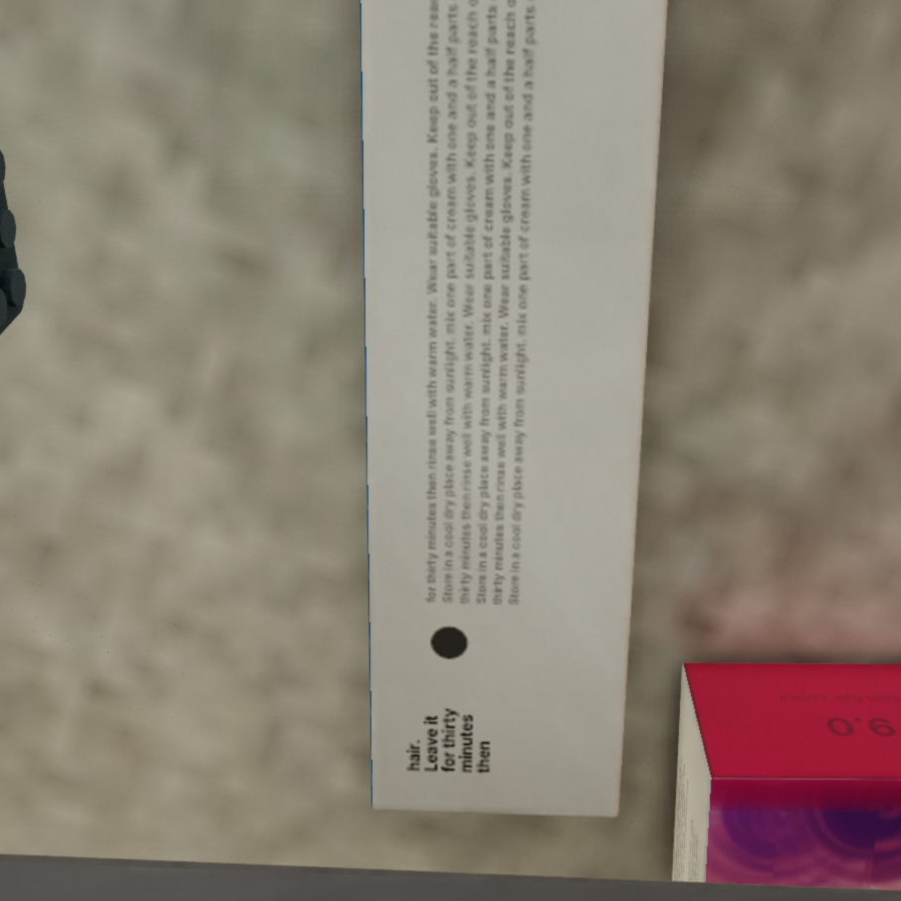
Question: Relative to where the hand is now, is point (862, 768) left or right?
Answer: Right.

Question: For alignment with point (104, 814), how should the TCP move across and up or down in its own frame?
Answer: Left: 68 mm, down: 121 mm.

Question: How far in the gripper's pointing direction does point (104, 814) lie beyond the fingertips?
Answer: Approximately 31 mm.

